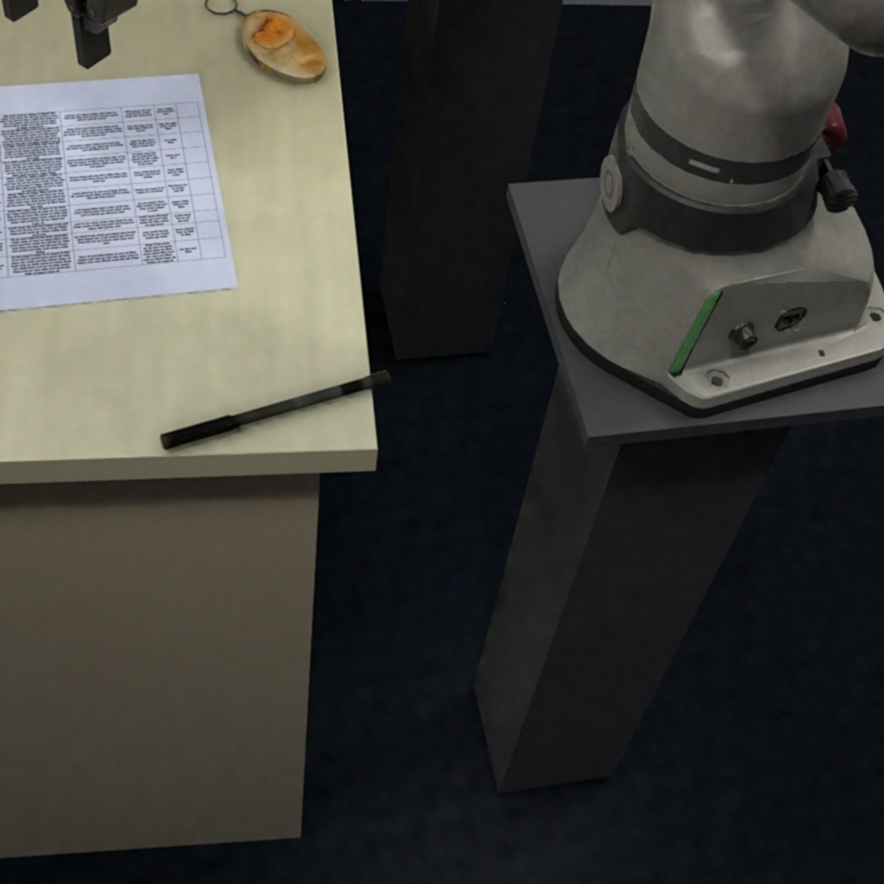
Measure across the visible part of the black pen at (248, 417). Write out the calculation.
True size ≈ 15.0 cm
Opposite edges: (160, 443), (389, 376)
Size in the image = √((389 - 160)² + (443 - 376)²) = 239 px
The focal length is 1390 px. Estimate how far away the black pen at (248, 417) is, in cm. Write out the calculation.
Distance from the camera = focal length · true size / size in the image = 1390 · 15.0 / 239 = 87.2 cm
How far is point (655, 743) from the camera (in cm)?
157.6
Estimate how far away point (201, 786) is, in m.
1.330
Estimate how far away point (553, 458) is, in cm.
115.8
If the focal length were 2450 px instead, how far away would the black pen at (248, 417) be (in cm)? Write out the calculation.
Distance from the camera = focal length · true size / size in the image = 2450 · 15.0 / 239 = 153.8 cm
